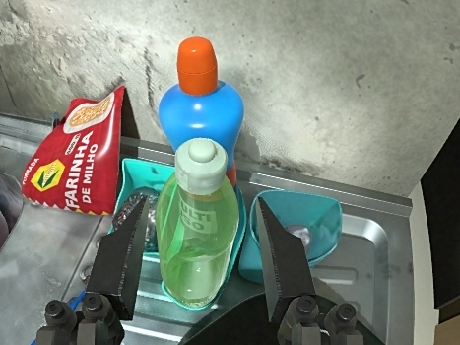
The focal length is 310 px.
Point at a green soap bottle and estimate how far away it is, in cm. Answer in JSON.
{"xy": [191, 229], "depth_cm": 18.1}
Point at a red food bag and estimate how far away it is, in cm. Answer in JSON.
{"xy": [59, 173], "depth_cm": 39.5}
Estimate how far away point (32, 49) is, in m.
0.392
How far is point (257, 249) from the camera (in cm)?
34.2
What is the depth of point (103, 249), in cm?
10.9
